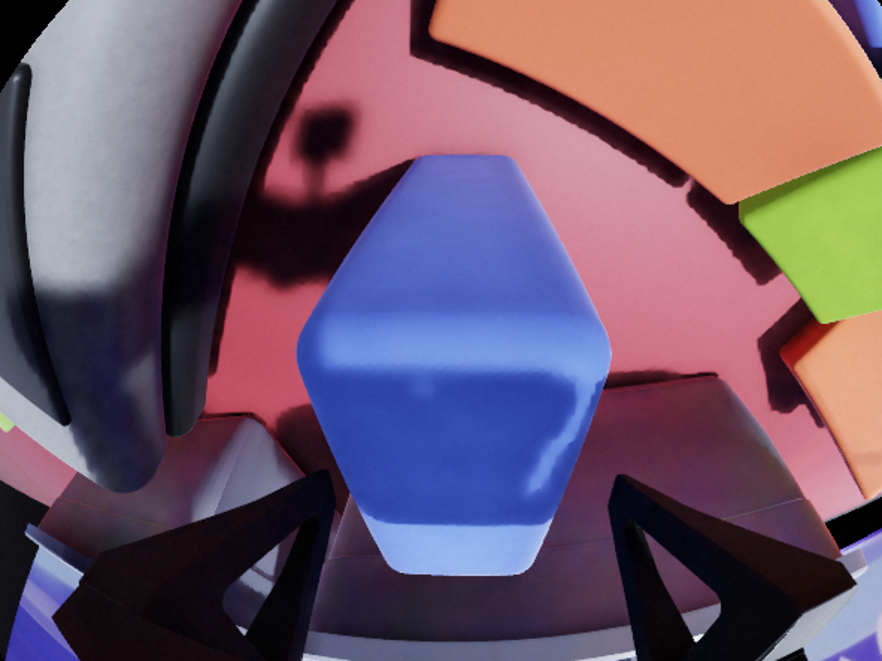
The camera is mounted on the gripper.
The gap between the jaw tips and the blue block at (461, 270) is about 65 millimeters.
The lateral shift required before the jaws line up with the orange block at (599, 29) is 58 millimeters right.
The orange block at (599, 29) lies ahead of the gripper tips, along the gripper axis, by 82 millimeters.
For the arm to point straight at the orange block at (599, 29), its up/down shift in the gripper's own frame is 178 millimeters up.
